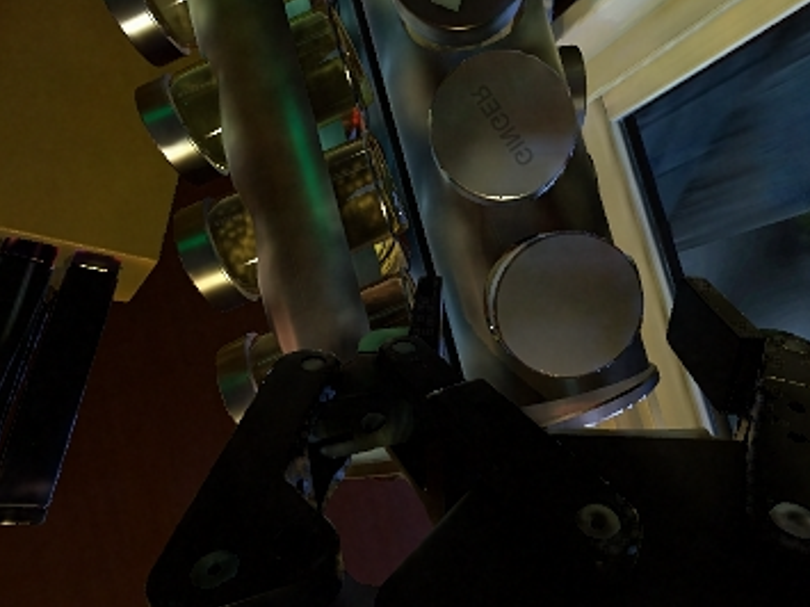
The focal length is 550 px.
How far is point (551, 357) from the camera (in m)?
0.163
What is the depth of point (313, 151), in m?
0.189
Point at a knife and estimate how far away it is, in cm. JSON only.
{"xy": [81, 313], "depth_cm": 25.7}
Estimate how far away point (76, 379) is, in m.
0.252
